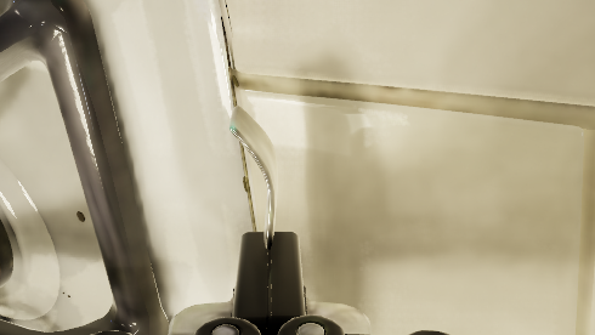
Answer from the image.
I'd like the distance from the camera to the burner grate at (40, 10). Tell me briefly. About 197 mm from the camera.
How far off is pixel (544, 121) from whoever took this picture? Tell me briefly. I'd estimate 149 mm.
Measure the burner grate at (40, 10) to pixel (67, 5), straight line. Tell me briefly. That's roughly 7 mm.
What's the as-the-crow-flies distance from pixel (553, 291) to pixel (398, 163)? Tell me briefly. They're about 41 mm apart.
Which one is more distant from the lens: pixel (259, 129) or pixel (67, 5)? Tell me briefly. pixel (67, 5)
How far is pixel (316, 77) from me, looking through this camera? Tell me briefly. It's 171 mm away.
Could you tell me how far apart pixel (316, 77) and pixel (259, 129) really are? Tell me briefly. I get 17 mm.
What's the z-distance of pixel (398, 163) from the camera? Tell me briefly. Roughly 170 mm from the viewpoint.
